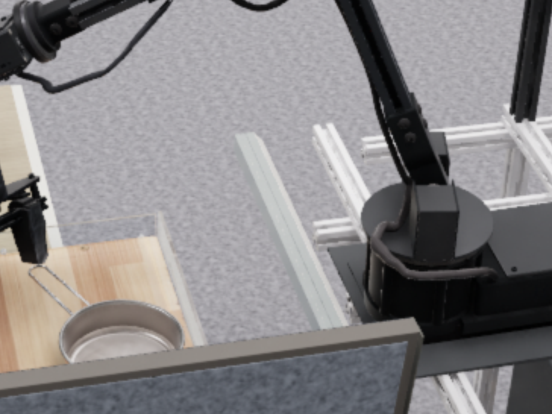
Not the pixel distance, the real one: how far is the point at (x=111, y=35) from the point at (x=325, y=264)? Measure in metres.
~0.74 m
Distance from camera: which is greater, the point at (x=325, y=264) or the silver vessel at (x=103, y=322)?
The point at (x=325, y=264) lies farther out.
Quick check: how far is the point at (x=434, y=307) from the silver vessel at (x=103, y=322)? Measure in metres.
Straight line: 0.26 m.
The point at (x=434, y=307) is how far from the camera? Measure in metres.
The depth is 1.31 m.
